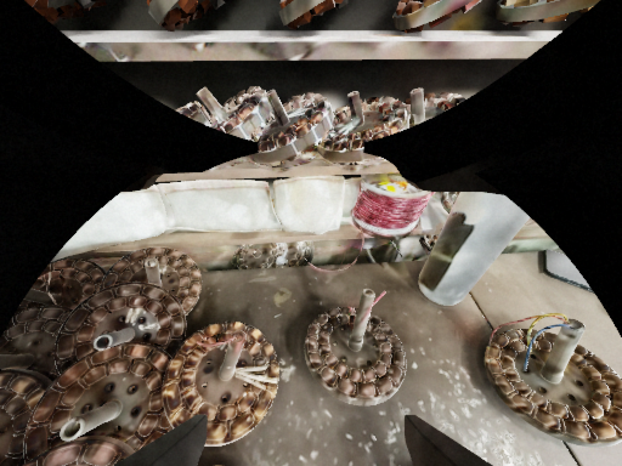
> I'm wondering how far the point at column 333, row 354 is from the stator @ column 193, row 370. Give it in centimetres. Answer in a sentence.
The actual distance between the stator @ column 193, row 370 and the point at column 333, row 354 is close to 17.3 cm.
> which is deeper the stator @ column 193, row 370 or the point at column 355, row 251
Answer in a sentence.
Ranking the stator @ column 193, row 370 and the point at column 355, row 251 by depth, the farther comes out as the point at column 355, row 251.
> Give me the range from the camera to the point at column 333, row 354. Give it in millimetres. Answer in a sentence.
Relative to the camera, the point at column 333, row 354 sits at a depth of 305 mm.
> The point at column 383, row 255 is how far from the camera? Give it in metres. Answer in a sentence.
From the viewpoint of this photo, the point at column 383, row 255 is 0.695 m away.
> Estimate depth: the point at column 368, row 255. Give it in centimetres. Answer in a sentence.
Looking through the camera, the point at column 368, row 255 is about 69.0 cm away.
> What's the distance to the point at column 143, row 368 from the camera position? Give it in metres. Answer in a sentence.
Along the camera's viewing axis, the point at column 143, row 368 is 0.288 m out.
